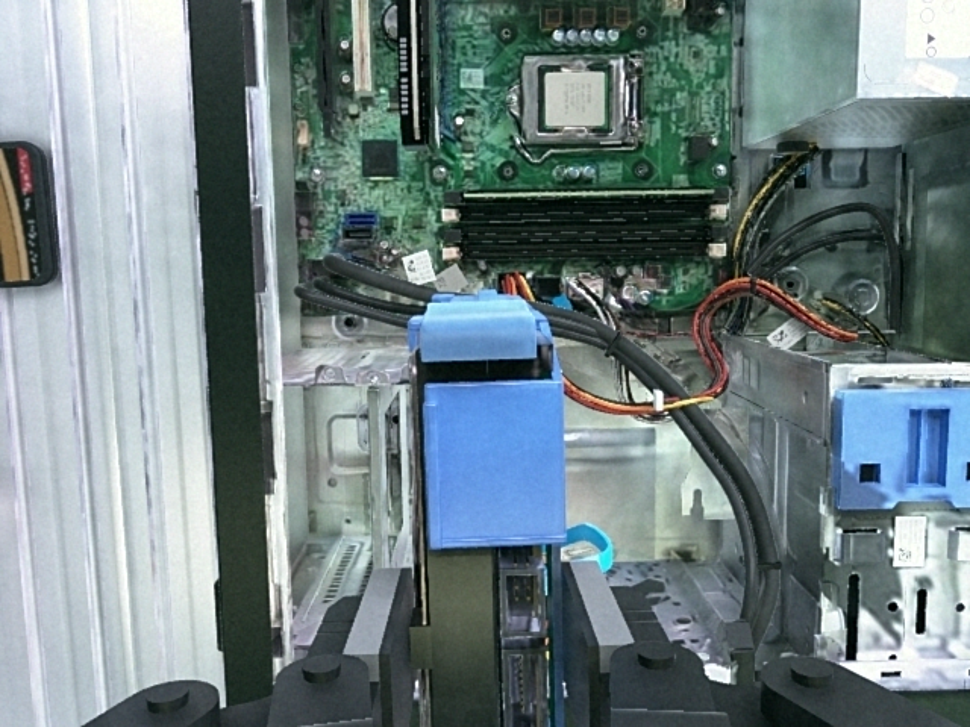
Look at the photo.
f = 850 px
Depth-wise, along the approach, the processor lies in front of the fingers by 34 cm.
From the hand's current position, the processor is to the right.
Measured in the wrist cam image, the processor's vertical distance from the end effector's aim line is 16 cm up.
